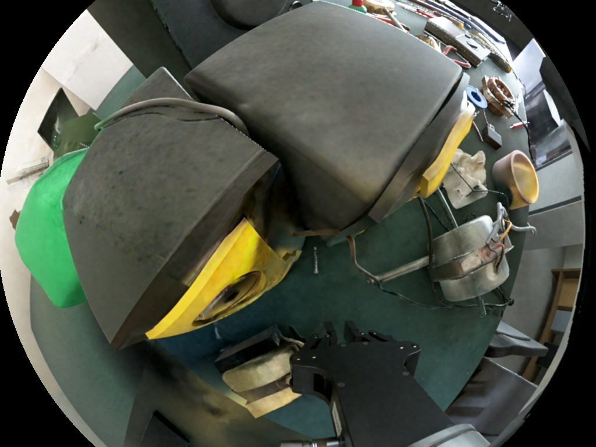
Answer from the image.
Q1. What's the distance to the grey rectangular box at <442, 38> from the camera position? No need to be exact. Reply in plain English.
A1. The grey rectangular box at <442, 38> has a depth from the camera of 26 cm.

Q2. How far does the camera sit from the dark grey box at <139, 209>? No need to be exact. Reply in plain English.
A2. The photo places the dark grey box at <139, 209> at a depth of 6 cm.

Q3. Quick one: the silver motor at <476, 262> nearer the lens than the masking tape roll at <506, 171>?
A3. yes

